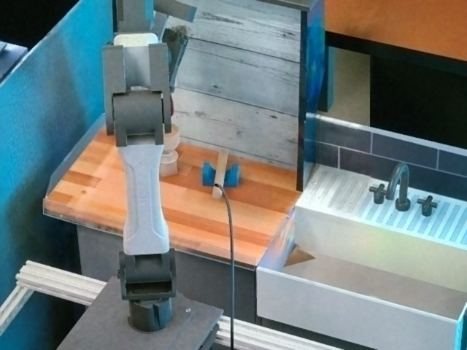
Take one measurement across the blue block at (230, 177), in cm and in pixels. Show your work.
Actual size ≈ 3.2 cm
Edges: (230, 168), (230, 187)
Size in pixels = 187 − 168 = 19 px
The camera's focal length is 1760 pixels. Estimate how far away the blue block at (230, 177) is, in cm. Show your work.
Distance from the camera = focal length × actual size / size in pixels = 1760 × 3.2 / 19 = 296.4 cm
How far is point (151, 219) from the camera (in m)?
2.512
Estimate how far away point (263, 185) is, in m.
2.988
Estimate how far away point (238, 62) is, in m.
2.920
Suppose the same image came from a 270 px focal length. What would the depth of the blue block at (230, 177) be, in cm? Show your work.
Distance from the camera = focal length × actual size / size in pixels = 270 × 3.2 / 19 = 45.5 cm
